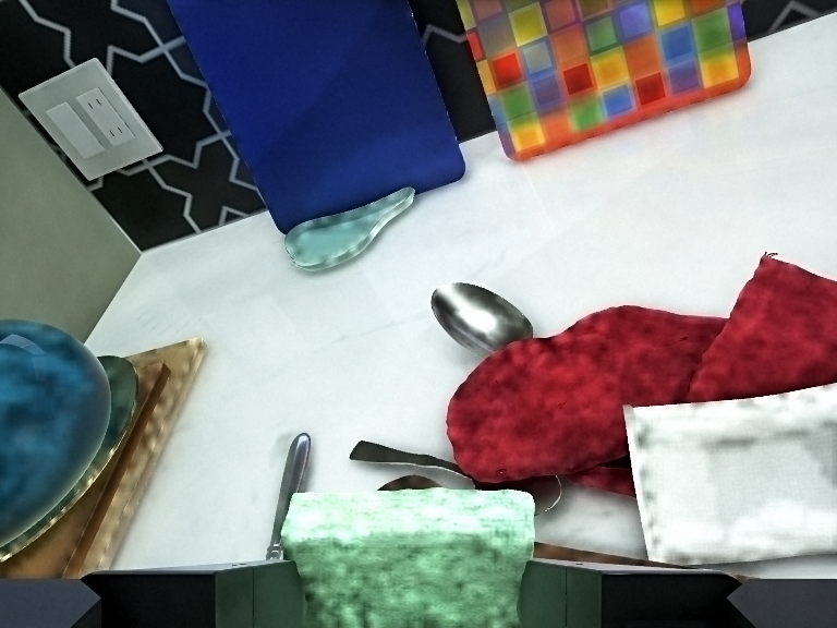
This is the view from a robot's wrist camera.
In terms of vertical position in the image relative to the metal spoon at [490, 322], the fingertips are further down.
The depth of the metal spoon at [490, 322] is 19.6 inches.
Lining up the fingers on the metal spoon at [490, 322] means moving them 2.1 inches right and 2.3 inches up.
